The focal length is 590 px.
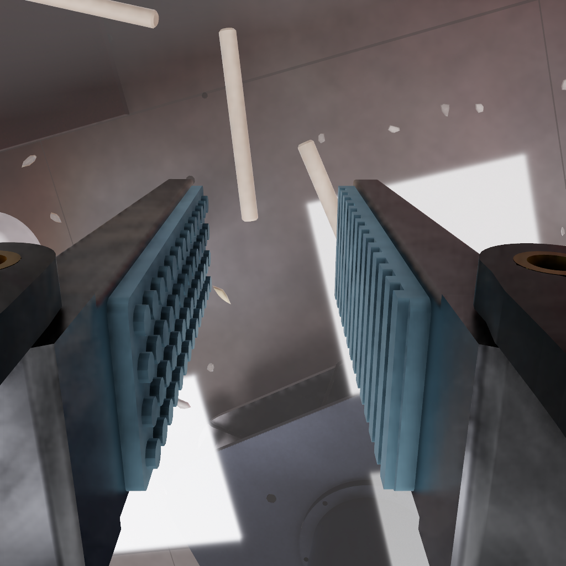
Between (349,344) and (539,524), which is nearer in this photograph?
(539,524)

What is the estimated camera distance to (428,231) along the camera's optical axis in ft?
0.246

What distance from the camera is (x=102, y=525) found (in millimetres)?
54

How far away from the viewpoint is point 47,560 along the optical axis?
47 mm

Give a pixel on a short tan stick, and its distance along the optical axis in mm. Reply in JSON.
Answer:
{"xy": [235, 87], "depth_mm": 142}

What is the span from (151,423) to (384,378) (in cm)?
2.5

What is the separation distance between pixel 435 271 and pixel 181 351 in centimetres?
4.1

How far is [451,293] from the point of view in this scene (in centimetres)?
5.4

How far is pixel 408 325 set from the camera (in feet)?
0.184

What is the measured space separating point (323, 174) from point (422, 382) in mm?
93

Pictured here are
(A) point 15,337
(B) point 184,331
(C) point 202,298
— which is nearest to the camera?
(A) point 15,337

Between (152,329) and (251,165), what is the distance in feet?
0.294

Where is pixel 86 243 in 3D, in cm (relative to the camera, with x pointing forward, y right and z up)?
(7.0, -2.3, 0.5)

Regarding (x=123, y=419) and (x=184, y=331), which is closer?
(x=123, y=419)

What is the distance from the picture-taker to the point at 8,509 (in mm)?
46

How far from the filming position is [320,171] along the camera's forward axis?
14.4cm

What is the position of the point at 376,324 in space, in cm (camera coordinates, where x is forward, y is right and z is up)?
(6.8, 1.1, -0.5)

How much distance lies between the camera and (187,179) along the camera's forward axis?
11.0cm
